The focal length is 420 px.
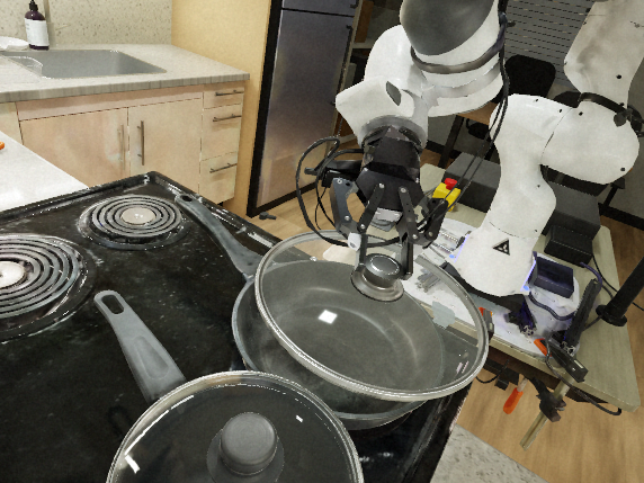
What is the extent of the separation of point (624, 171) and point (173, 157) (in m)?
1.82

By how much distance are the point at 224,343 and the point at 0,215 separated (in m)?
0.45

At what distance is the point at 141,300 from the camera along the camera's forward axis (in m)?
0.59

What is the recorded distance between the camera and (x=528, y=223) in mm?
820

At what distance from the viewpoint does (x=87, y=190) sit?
78.8 centimetres

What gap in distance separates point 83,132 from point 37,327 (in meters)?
1.32

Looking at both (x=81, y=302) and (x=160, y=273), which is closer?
(x=81, y=302)

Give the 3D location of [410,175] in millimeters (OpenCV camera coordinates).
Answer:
(104, -78, 490)

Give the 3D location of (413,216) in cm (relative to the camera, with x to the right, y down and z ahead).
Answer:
(10.2, -2.8, 46.6)

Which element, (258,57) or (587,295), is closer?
(587,295)

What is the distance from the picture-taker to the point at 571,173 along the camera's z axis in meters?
0.76

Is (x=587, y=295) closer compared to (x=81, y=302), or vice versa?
(x=81, y=302)

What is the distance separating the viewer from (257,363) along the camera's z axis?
514 mm

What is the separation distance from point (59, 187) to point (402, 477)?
2.847 ft

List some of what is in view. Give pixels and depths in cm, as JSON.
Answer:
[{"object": "grey pot", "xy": [144, 359], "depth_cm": 39.8}, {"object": "drawer", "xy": [213, 169], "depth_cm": 227.1}]

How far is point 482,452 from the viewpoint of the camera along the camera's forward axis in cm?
56.0

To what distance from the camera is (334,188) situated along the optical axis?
0.47 metres

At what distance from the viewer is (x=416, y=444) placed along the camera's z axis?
49.1 centimetres
